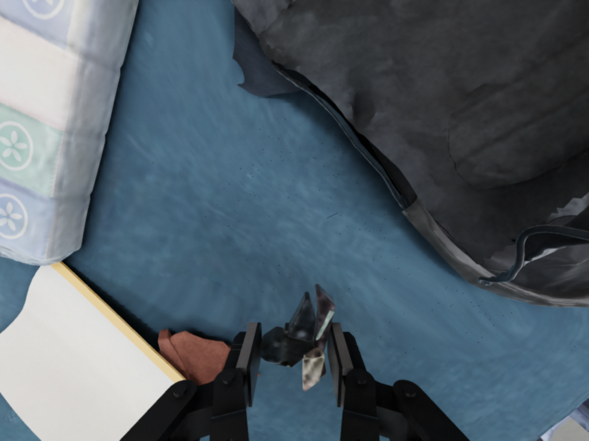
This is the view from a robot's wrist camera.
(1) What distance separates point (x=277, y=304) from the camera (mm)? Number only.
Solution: 243
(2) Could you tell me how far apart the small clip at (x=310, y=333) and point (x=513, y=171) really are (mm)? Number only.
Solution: 123
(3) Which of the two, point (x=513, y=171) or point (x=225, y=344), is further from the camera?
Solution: point (x=225, y=344)
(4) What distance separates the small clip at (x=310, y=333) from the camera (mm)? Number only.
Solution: 143
